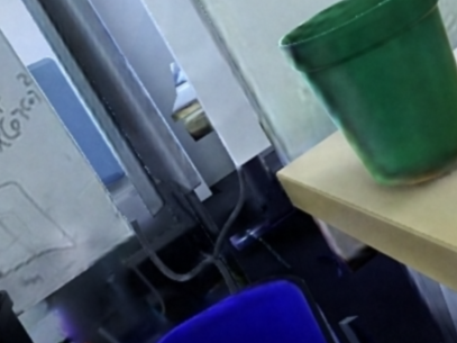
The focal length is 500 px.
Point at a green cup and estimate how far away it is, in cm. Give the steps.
Pixel: (373, 38)
Edge pixels: (330, 117), (454, 55)
Span in the image = sqrt((454 - 330)^2 + (117 - 55)^2) = 139 px
True span ≈ 6.2 cm
Distance = focal length * true span / span in the image = 500 * 6.2 / 139 = 22.3 cm
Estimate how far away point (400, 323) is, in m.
1.193
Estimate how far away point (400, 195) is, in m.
0.237
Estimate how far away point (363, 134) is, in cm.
23.7
